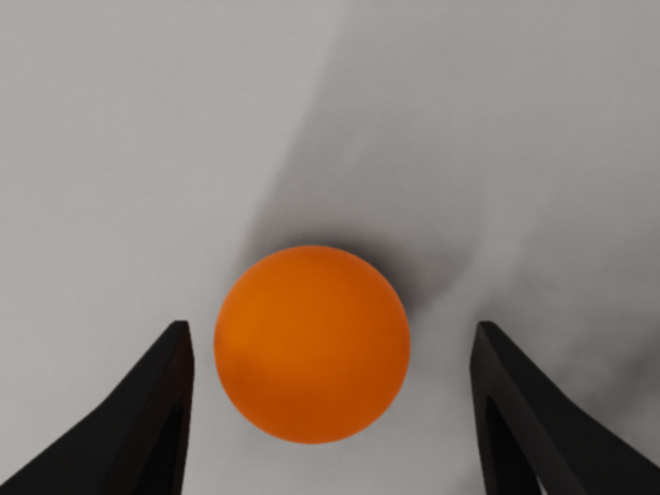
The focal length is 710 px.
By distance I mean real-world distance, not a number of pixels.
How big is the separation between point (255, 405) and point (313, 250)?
0.105 feet

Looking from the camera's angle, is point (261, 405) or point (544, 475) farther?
point (261, 405)

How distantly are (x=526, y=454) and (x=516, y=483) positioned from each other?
0.02 metres

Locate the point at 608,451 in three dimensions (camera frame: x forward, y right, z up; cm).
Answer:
(10.1, 3.9, -2.9)

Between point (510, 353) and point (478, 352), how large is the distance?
0.049 ft

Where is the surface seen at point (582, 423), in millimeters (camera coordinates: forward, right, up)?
(108, 38, -26)

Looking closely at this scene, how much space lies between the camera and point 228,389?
0.14 m

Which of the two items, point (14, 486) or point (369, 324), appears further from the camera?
point (369, 324)

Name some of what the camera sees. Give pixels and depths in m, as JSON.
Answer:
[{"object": "orange ping pong ball", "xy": [281, 337], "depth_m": 0.129}]

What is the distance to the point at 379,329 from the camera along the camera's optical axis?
0.437ft

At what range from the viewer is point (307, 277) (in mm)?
134

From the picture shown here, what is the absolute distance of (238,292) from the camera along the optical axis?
0.14 m

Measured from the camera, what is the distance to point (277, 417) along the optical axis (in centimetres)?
13.3

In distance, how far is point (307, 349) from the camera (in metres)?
0.13

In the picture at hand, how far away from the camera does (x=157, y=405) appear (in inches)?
4.67

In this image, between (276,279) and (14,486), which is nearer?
(14,486)

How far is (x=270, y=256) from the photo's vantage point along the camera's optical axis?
144 millimetres
